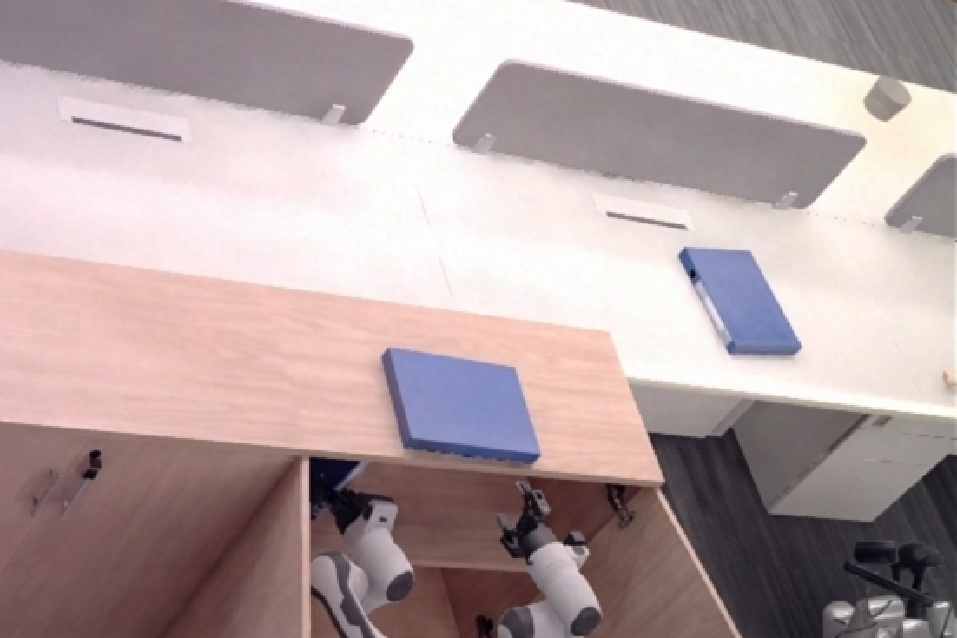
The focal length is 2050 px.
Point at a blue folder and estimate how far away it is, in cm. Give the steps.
Location: (732, 291)
Opposite edges: (711, 248), (767, 354)
Apparent size = sqrt((767 - 711)^2 + (354 - 248)^2) = 120 px
Actual size: about 32.2 cm
Depth = focal length * actual size / apparent size = 2050 * 32.2 / 120 = 550.1 cm
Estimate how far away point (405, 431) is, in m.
4.135
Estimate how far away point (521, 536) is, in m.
4.137
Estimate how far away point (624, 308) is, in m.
5.019
